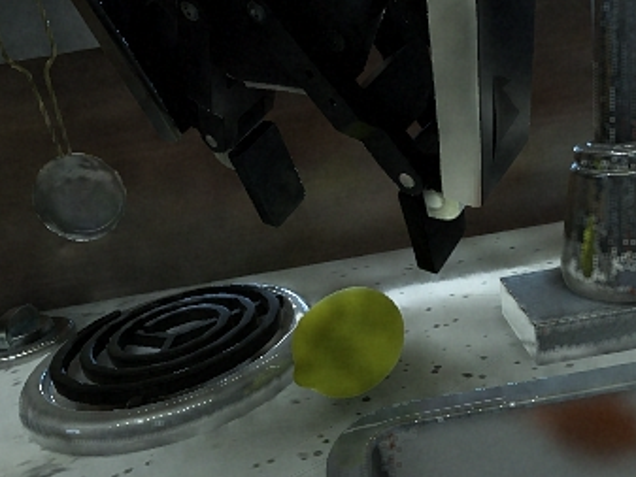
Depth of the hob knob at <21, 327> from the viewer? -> ~331 mm
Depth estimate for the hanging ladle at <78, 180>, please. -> ~306 mm
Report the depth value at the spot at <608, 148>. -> ~205 mm
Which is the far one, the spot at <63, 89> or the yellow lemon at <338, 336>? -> the spot at <63, 89>
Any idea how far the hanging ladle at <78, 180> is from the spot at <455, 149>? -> ~229 mm
